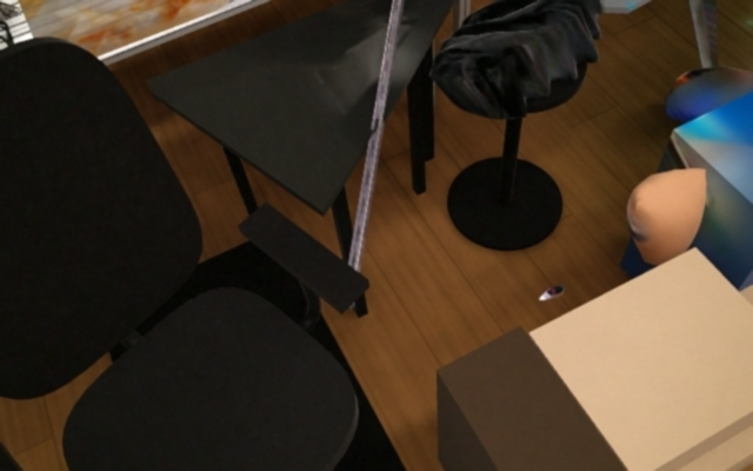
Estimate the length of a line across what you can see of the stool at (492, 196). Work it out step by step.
Physical size: about 33.1 cm
Edge pixels: (450, 218), (543, 170)
Size in the image = sqrt((543 - 450)^2 + (218 - 170)^2) = 105 px
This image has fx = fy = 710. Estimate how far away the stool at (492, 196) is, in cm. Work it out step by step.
Depth = focal length * physical size / size in the image = 710 * 33.1 / 105 = 223.8 cm
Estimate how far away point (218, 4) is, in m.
1.580
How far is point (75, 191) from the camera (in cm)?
110.9
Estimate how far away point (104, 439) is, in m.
1.298
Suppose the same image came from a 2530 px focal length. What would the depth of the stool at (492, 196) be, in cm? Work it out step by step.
Depth = focal length * physical size / size in the image = 2530 * 33.1 / 105 = 797.6 cm
